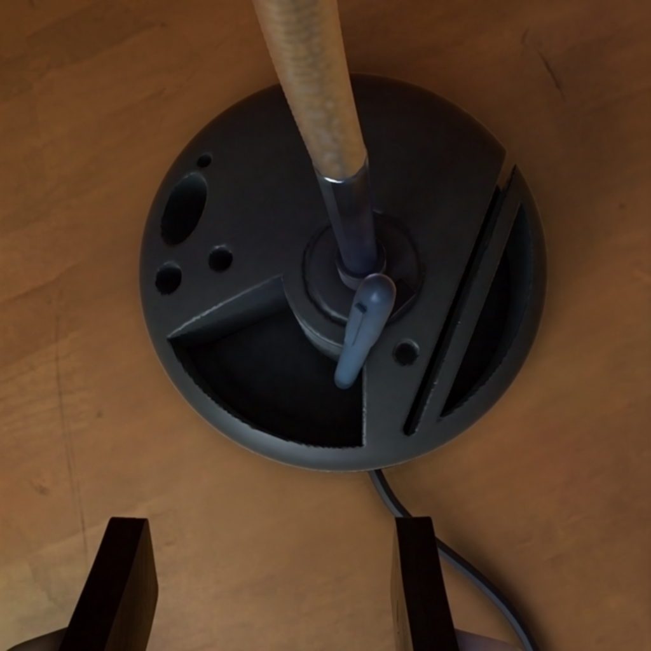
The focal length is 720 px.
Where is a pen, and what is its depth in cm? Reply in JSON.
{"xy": [367, 318], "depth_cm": 18.1}
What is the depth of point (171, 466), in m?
0.328
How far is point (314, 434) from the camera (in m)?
0.298
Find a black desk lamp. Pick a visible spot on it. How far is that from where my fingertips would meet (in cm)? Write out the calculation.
Where the fingertips would meet: pixel (274, 541), depth ≈ 14.4 cm
Black desk lamp: pixel (282, 212), depth ≈ 26.6 cm
Ahead = object depth − fingertip depth = 26.6 − 14.4 = 12.2 cm
Right of the fingertips ≈ -0.6 cm
Down from the fingertips ≈ -8.5 cm
Total distance = √(ahead² + right² + down²) = √(12.2² + (-0.6)² + (-8.5)²) = 14.9 cm
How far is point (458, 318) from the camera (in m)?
0.269
